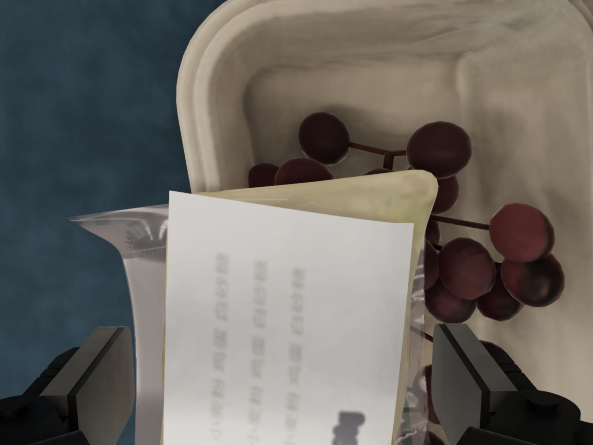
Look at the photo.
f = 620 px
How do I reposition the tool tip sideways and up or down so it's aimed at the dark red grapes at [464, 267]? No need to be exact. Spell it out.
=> five centimetres to the right, then one centimetre up
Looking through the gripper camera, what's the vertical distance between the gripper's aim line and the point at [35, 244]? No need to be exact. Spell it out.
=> one centimetre up
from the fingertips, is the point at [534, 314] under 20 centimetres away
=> yep
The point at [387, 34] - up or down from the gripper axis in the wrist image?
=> up
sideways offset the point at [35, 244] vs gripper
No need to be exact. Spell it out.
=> nine centimetres to the left
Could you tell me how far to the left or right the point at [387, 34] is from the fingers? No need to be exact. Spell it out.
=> three centimetres to the right
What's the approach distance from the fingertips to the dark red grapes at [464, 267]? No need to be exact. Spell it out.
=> four centimetres
